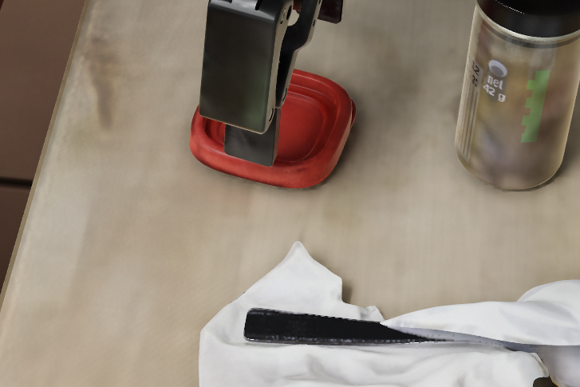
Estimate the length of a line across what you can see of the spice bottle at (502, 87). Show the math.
Real size ≈ 4.7 cm
Endpoints: (463, 81), (575, 100)
Size in pixels = √((575 - 463)² + (100 - 81)²) = 114 px
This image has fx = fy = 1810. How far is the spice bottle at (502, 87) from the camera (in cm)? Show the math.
Depth = focal length · real size / size in pixels = 1810 · 4.7 / 114 = 74.6 cm
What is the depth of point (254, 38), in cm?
66.7
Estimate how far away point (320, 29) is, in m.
0.848
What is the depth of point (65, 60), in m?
2.116
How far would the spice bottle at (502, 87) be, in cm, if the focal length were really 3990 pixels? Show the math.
Depth = focal length · real size / size in pixels = 3990 · 4.7 / 114 = 164.5 cm
